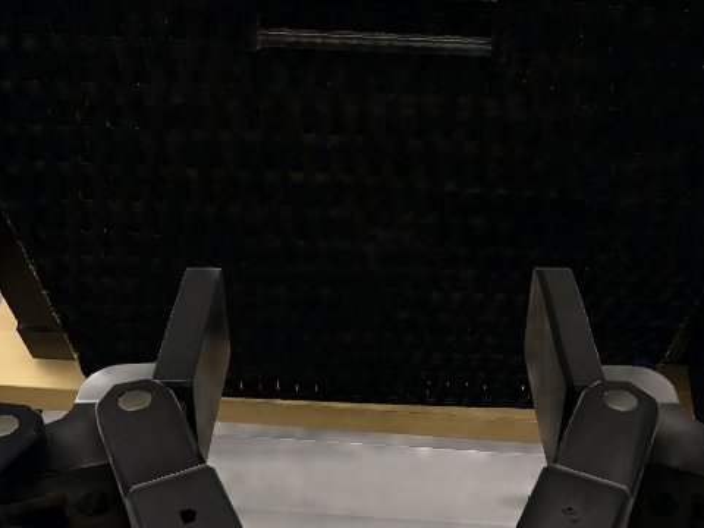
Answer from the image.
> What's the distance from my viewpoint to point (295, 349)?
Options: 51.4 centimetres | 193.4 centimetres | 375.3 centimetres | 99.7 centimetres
51.4 centimetres
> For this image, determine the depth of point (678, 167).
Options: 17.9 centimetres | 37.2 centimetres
37.2 centimetres
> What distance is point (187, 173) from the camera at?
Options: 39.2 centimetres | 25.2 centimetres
39.2 centimetres
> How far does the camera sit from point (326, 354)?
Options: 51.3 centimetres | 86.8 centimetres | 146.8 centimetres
51.3 centimetres
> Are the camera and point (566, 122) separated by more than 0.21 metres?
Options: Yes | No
Yes
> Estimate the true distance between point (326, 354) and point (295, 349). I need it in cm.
1.6 centimetres
